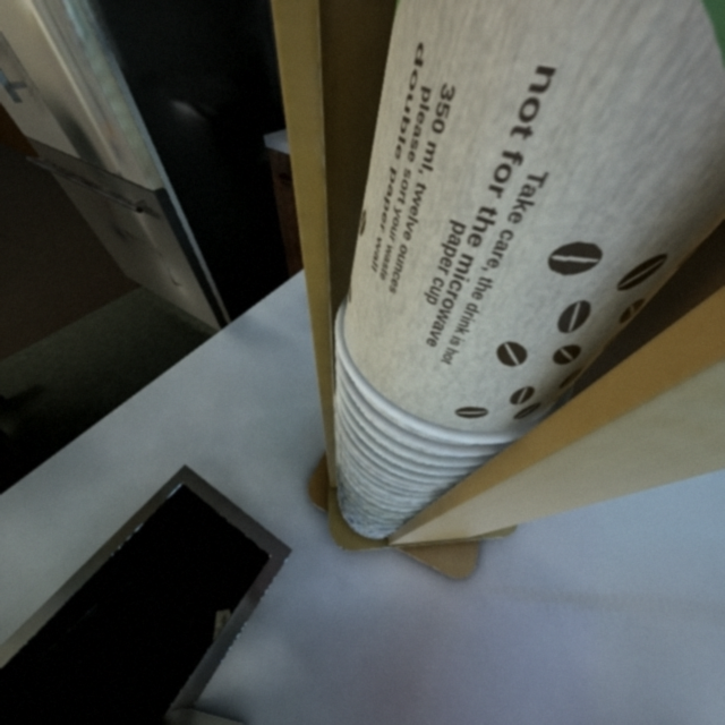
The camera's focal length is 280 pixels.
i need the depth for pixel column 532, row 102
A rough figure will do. 3 centimetres
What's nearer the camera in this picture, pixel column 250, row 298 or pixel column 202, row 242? pixel column 202, row 242
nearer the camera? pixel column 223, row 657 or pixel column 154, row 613 pixel column 223, row 657
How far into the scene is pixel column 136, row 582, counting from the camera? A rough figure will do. 45 centimetres
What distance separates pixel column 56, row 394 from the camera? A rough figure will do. 136 centimetres
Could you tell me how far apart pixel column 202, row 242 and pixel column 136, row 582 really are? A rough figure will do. 124 centimetres
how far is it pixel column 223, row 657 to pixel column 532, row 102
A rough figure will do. 42 centimetres
